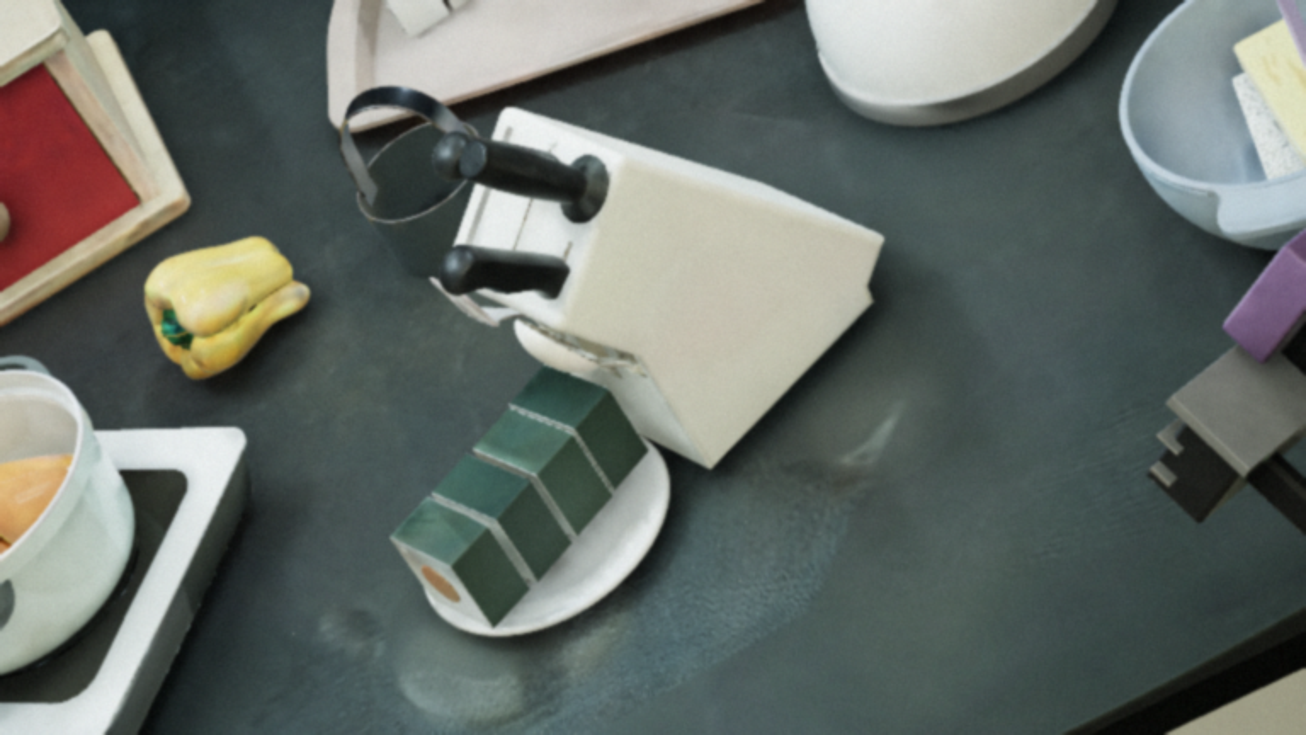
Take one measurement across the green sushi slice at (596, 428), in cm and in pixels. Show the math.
Real size ~ 4.9 cm
Edges: (534, 377), (637, 462)
Size in pixels = sqrt((637 - 534)**2 + (462 - 377)**2) = 134 px
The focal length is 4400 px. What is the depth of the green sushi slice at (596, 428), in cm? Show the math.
Distance = focal length * real size / size in pixels = 4400 * 4.9 / 134 = 160.9 cm
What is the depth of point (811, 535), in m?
1.562
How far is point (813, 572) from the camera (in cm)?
154.9
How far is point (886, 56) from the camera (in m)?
1.674
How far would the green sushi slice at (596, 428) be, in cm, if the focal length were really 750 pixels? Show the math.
Distance = focal length * real size / size in pixels = 750 * 4.9 / 134 = 27.4 cm
